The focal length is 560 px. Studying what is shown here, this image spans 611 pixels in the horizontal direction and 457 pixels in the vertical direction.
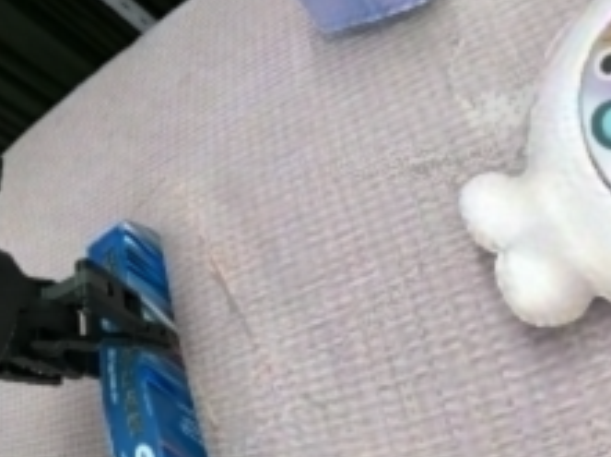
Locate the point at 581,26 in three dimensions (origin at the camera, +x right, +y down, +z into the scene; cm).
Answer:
(13.9, -10.0, 24.4)

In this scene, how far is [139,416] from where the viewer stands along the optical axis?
0.341 meters

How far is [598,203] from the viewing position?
8.42 inches

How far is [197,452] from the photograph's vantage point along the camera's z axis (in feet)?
1.128

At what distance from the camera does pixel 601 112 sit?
224 mm

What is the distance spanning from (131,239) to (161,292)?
4.6cm

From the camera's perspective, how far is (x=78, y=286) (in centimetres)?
29.1

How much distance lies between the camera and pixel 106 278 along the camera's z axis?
31.1 cm

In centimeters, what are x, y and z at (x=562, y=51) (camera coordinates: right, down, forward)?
(12.8, -8.7, 24.8)

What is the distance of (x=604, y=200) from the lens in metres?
0.212

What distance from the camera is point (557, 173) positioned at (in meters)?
0.232

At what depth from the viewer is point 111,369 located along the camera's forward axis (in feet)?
1.222

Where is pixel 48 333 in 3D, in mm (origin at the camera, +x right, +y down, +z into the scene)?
(-152, 65, 305)
